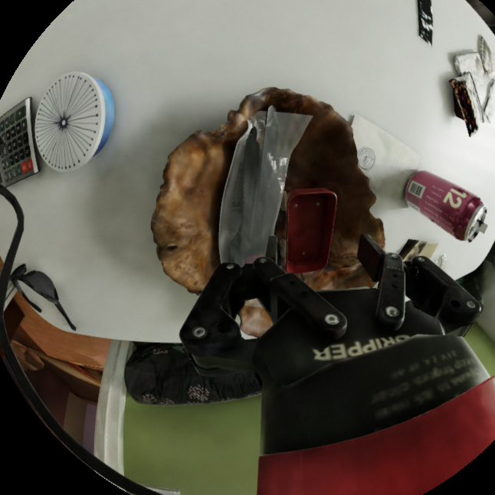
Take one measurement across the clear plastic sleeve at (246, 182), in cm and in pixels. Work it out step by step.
Actual size ≈ 5.5 cm
Edge pixels: (227, 176), (282, 194)
Apparent size = √((282 - 227)² + (194 - 176)²) = 58 px
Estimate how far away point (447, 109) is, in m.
0.22
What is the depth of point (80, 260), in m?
0.21
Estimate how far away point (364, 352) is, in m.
0.06
